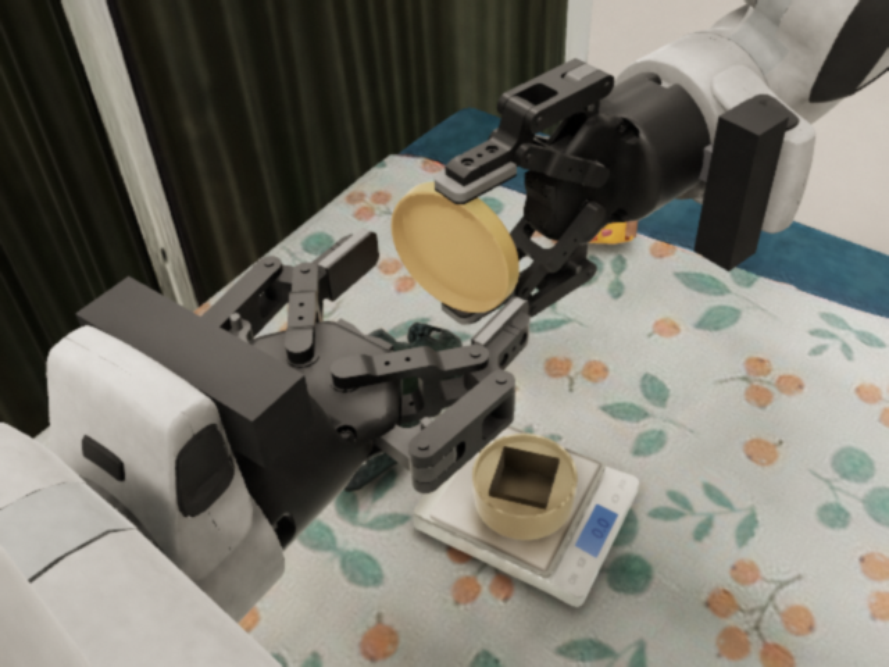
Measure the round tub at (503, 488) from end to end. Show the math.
Physical size ≈ 7.2 cm
Endpoints: (525, 433), (525, 540)
Size in the image = 540 - 433 = 107 px
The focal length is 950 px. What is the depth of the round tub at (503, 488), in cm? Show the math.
Distance from the camera = focal length × physical size / size in the image = 950 × 7.2 / 107 = 63.9 cm
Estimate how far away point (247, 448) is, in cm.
32.2
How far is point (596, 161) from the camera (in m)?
0.51
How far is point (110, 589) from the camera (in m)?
0.23
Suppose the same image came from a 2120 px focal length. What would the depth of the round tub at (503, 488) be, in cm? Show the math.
Distance from the camera = focal length × physical size / size in the image = 2120 × 7.2 / 107 = 142.7 cm
